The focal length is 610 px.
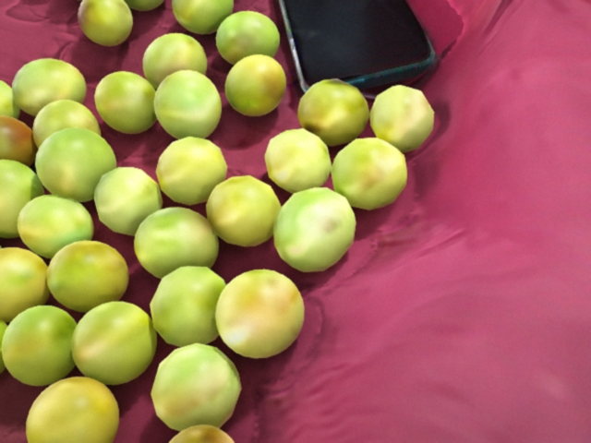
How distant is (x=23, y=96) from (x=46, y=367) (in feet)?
0.513

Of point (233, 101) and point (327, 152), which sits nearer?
point (327, 152)

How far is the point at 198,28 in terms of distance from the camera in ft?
1.157

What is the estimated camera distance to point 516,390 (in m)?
0.193

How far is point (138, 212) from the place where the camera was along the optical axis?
0.923ft

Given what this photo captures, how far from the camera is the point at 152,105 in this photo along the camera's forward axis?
1.059ft

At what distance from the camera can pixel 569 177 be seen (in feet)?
0.710

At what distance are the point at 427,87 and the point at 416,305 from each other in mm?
152

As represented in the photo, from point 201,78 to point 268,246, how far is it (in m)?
0.093

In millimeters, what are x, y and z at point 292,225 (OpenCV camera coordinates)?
(-1, 2, 261)

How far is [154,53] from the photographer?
12.83 inches

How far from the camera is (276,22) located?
0.364m

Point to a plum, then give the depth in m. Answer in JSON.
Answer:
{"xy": [167, 237], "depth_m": 0.262}

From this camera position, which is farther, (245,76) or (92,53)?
(92,53)

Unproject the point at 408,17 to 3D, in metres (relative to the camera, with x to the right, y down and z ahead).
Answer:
(0.064, -0.115, 0.342)

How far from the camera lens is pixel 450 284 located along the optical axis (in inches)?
8.38

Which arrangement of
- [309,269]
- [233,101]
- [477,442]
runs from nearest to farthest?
[477,442] < [309,269] < [233,101]

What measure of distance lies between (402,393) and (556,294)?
0.195ft
